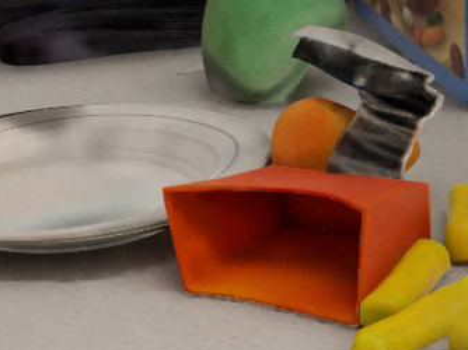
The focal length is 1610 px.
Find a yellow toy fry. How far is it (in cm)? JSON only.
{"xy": [397, 342], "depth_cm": 47.2}
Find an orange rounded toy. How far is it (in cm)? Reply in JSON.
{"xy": [353, 144], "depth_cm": 56.2}
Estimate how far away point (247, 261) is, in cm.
54.9
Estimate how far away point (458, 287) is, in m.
0.496
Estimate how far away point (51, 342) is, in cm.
50.9
